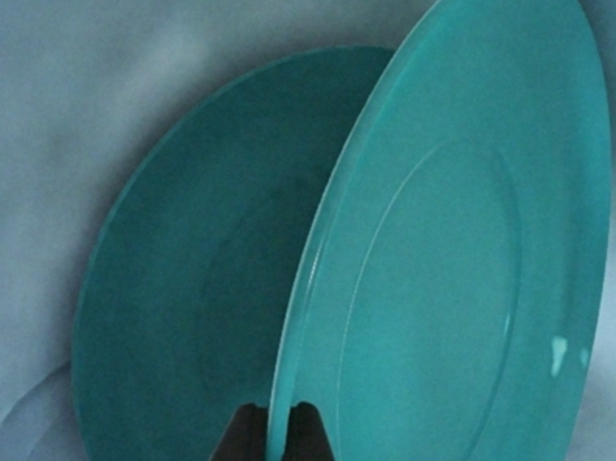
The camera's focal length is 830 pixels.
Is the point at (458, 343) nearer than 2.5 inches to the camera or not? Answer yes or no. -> no
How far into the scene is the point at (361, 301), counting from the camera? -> 3.8 inches
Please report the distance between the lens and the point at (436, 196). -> 4.2 inches
